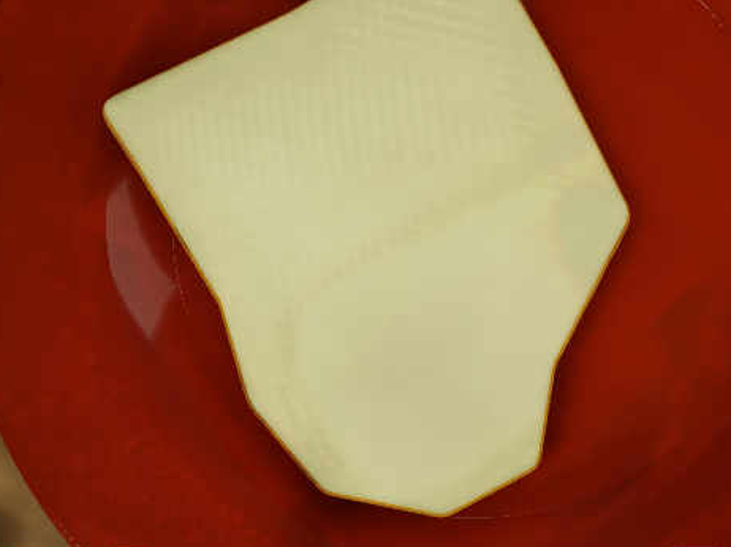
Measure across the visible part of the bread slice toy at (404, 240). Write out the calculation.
True span ≈ 11.8 cm
Edges: (289, 11), (524, 475)
Apparent span = √((524 − 289)² + (475 − 11)²) = 520 px
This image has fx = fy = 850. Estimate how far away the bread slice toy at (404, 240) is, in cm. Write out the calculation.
Depth = focal length × true span ÷ apparent span = 850 × 11.8 ÷ 520 = 19.3 cm
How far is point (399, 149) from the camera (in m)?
0.192
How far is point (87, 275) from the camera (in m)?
0.211
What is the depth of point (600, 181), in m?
0.192
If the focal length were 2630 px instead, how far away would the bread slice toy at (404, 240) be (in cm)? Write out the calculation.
Depth = focal length × true span ÷ apparent span = 2630 × 11.8 ÷ 520 = 59.7 cm
